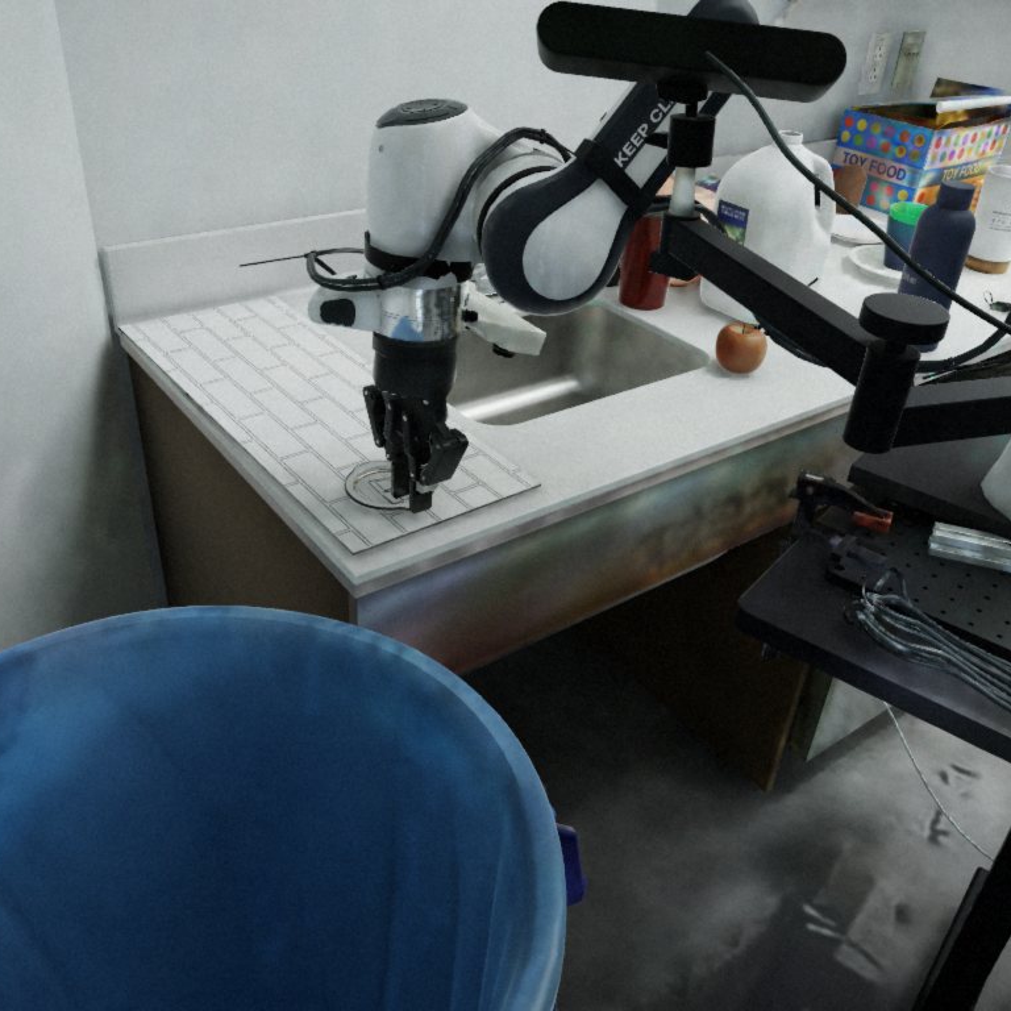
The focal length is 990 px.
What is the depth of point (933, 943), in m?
1.59
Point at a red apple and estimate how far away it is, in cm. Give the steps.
Position in the image: (737, 342)
Endpoints: (715, 348), (767, 348)
Size in the image = 767 - 715 = 52 px
True size: about 6.4 cm
Depth = focal length * true size / size in the image = 990 * 6.4 / 52 = 121.8 cm
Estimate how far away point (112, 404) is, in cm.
131.5
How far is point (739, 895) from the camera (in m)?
1.64
